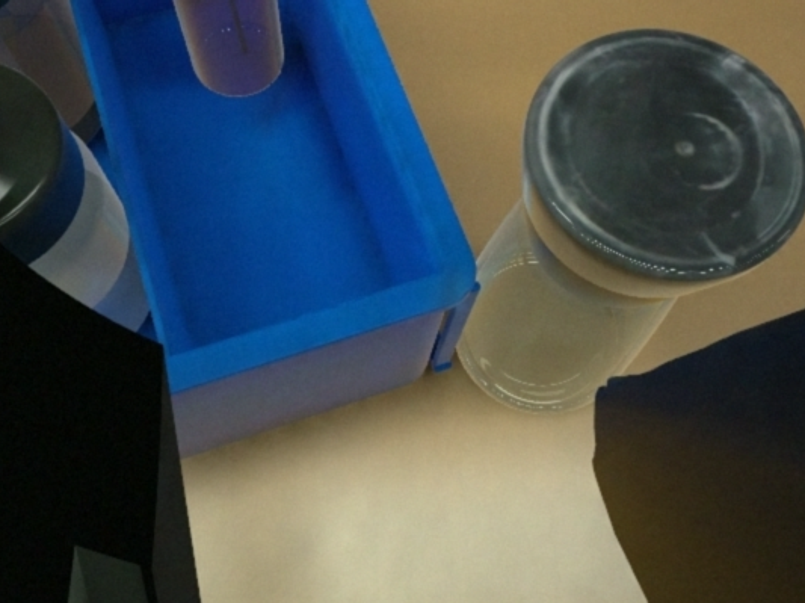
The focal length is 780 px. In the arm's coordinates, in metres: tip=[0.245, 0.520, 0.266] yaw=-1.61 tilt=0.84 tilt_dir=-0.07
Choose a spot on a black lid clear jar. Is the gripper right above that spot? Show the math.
Black lid clear jar: pixel (639, 118)
Where the gripper would land: (355, 501)
Gap right in the picture ≈ 0.062 m
Gap up in the picture ≈ 0.068 m
Picture right, in the arm's axes = (cos(yaw), sin(yaw)) = (cos(-1.61), sin(-1.61)) = (-0.039, -0.999)
Picture up, in the arm's axes = (-sin(yaw), cos(yaw)) = (0.999, -0.039)
Move = gap right * picture right + gap up * picture up = 0.062 * (-0.039, -0.999) + 0.068 * (0.999, -0.039) = (0.066, -0.065) m
Target = tip + move = (0.245, 0.520) + (0.066, -0.065) = (0.311, 0.455) m
Distance to move = sqrt(0.066^2 + (-0.065)^2) = 0.093 m
Lined up (within 0.02 m)? 0.093 >= 0.02, so no
